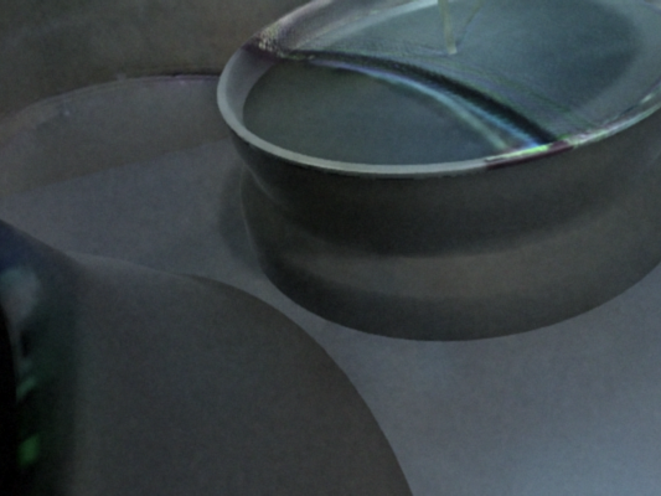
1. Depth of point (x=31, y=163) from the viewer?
The camera is 583 millimetres from point (x=31, y=163).
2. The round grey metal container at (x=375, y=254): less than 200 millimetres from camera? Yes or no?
No
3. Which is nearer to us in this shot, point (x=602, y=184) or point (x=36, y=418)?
It looks like point (x=36, y=418) is nearer.
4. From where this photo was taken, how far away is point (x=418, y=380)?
Around 259 millimetres.
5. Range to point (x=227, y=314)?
Close to 272 millimetres.
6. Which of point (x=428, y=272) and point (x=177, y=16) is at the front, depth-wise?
Point (x=428, y=272) is nearer.
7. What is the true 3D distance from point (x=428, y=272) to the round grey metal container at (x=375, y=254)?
Around 35 millimetres, point to point.
